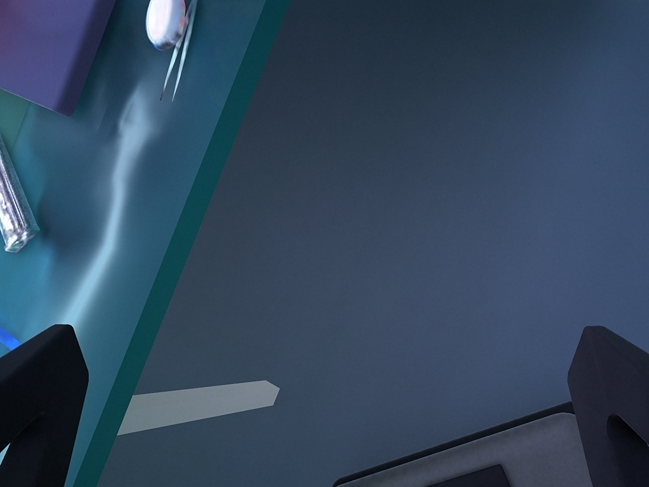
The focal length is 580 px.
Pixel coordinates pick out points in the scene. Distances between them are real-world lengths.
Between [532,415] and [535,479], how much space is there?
13.0 cm

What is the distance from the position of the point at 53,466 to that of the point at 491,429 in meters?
0.98

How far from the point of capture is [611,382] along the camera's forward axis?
0.297ft

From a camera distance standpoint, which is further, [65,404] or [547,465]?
[547,465]

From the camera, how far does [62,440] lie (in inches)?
3.80

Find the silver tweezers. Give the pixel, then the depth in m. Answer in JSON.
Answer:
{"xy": [192, 11], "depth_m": 0.556}

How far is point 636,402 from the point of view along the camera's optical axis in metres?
0.08

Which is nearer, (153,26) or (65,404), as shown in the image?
(65,404)

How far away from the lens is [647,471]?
8.9 centimetres

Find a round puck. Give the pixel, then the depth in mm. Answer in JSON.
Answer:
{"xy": [165, 27], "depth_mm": 544}

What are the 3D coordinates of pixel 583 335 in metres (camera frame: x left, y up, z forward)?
(-0.045, -0.016, 0.100)

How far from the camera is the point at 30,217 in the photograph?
1.998 feet

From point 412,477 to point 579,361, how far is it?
2.983 feet

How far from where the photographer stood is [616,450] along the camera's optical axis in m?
0.09

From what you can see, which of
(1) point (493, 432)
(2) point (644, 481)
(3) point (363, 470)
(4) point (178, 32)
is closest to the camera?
(2) point (644, 481)

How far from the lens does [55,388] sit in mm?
94

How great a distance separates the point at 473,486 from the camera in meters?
0.88

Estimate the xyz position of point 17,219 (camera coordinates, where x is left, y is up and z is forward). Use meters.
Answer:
(0.323, 0.025, 0.607)

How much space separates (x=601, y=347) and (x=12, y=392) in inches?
3.55
